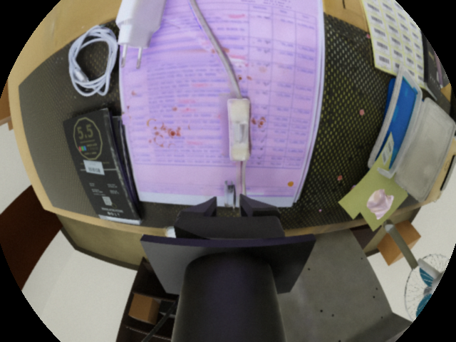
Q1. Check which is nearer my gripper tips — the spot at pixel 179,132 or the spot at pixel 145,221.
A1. the spot at pixel 179,132

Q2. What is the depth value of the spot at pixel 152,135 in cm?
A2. about 16.5 cm

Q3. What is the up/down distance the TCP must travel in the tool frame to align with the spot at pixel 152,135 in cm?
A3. up by 7.6 cm

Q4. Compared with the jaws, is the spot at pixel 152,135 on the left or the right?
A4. left

